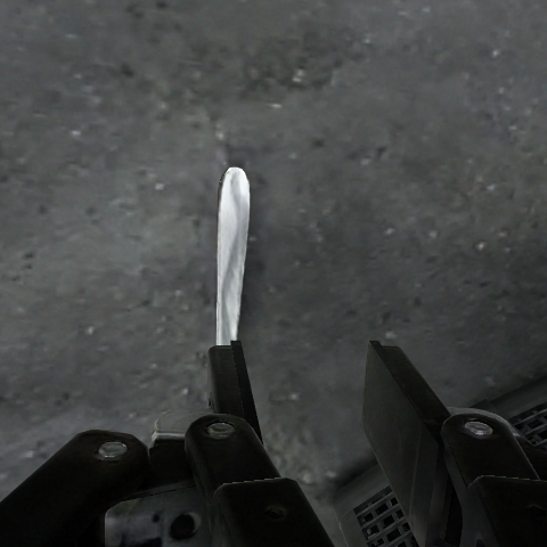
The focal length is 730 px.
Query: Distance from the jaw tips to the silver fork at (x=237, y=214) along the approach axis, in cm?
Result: roughly 11.6 cm
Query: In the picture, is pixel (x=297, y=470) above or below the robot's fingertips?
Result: below
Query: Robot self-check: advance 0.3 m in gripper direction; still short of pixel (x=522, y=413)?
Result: no
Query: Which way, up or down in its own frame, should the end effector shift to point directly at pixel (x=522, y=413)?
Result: down
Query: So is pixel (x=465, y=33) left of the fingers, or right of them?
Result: right
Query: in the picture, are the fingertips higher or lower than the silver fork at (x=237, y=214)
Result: lower
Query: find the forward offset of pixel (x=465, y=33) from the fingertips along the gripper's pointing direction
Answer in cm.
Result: roughly 12.2 cm
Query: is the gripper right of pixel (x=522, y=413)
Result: no
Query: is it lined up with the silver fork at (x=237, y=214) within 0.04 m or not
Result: yes
